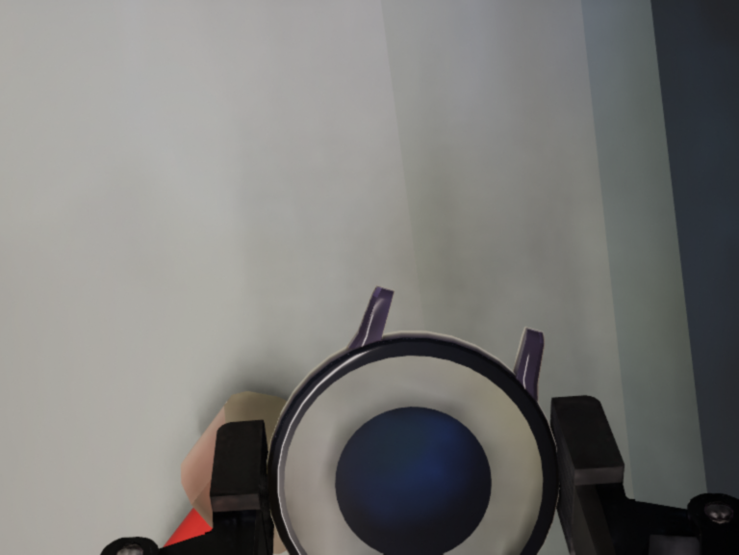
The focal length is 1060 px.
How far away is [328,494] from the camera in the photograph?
0.173m

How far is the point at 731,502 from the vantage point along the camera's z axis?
154 millimetres

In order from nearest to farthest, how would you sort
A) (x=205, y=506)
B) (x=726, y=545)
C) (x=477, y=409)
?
1. (x=726, y=545)
2. (x=477, y=409)
3. (x=205, y=506)

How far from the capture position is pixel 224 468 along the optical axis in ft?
0.546

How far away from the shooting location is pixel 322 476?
17.3 centimetres

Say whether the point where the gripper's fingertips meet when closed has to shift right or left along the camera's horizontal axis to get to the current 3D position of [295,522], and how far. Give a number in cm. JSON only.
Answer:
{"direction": "left", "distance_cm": 1.9}

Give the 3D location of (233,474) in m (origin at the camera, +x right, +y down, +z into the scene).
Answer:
(-0.021, 0.031, 0.165)

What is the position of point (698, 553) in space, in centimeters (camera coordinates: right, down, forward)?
(4.7, 4.0, 15.4)

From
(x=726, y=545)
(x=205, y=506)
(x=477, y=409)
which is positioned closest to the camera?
(x=726, y=545)

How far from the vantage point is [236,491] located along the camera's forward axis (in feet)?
0.530

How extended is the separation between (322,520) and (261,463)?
15mm

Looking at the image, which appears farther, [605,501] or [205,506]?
[205,506]

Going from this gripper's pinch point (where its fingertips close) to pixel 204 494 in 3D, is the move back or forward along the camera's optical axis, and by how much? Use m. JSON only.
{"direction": "forward", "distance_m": 0.054}

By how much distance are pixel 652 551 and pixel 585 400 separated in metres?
0.029

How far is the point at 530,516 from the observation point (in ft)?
0.571

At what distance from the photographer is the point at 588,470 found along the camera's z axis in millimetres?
162

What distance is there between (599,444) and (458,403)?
0.023 meters

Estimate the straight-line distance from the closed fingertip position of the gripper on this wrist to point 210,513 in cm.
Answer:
7.1

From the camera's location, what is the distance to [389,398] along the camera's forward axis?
17.2 cm

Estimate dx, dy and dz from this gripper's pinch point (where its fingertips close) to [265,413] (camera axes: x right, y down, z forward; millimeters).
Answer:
(-31, 0, 62)

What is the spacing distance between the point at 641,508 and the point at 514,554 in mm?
26

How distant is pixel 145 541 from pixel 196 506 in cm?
8.1

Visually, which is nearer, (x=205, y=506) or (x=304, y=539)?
(x=304, y=539)

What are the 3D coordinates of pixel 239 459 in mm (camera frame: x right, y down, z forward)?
(-21, 29, 168)

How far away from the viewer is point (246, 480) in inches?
6.45

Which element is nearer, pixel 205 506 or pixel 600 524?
pixel 600 524
